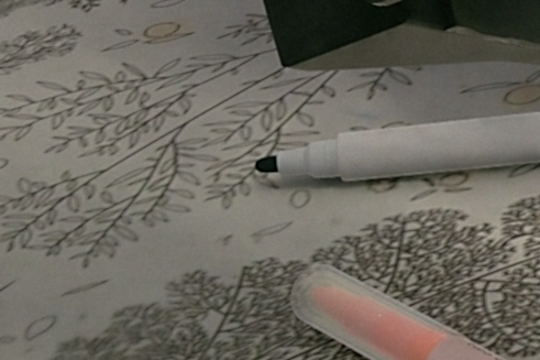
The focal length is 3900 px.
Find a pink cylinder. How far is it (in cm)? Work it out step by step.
Location: (400, 328)
Edges: (358, 352), (388, 296)
Apparent span = √((388 − 358)² + (352 − 296)²) = 64 px
Real span ≈ 1.1 cm
Distance = focal length × real span ÷ apparent span = 3900 × 1.1 ÷ 64 = 67.0 cm
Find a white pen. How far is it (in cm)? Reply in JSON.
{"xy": [428, 144], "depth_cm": 74.1}
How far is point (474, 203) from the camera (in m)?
0.733
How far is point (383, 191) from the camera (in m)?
0.743
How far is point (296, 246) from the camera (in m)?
0.729
